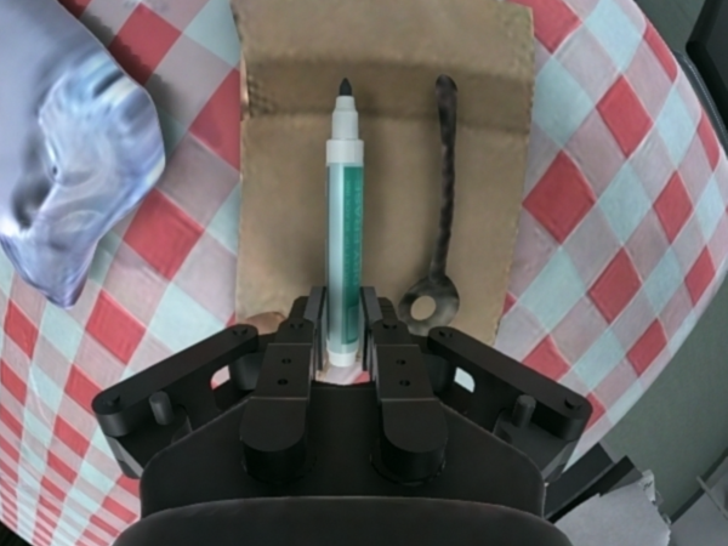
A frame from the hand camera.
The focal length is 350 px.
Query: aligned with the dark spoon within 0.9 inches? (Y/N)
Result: N
